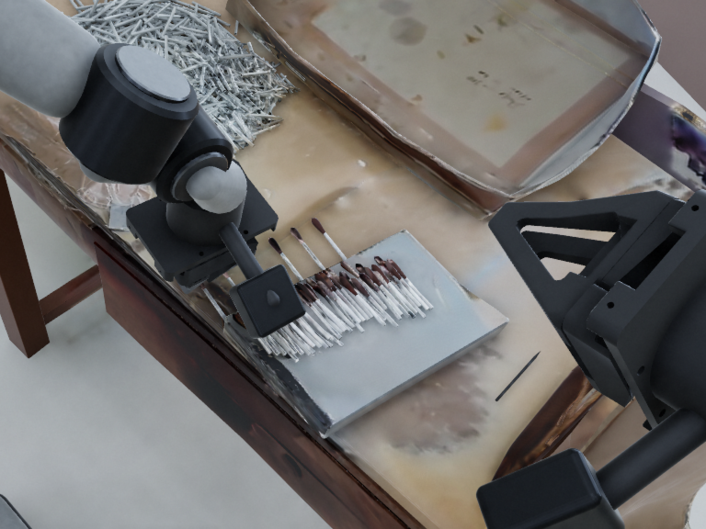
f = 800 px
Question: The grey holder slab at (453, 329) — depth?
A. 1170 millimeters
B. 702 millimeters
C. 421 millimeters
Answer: B. 702 millimeters

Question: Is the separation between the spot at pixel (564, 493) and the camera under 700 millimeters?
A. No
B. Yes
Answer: B. Yes

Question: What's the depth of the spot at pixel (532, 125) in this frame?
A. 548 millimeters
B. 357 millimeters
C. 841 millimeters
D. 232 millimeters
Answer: C. 841 millimeters

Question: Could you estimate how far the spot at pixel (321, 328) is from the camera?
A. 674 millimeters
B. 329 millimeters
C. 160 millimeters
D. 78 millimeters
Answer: A. 674 millimeters

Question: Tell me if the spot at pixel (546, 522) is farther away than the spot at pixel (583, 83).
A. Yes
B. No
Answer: B. No

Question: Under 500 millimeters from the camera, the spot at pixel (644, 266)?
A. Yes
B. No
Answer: A. Yes

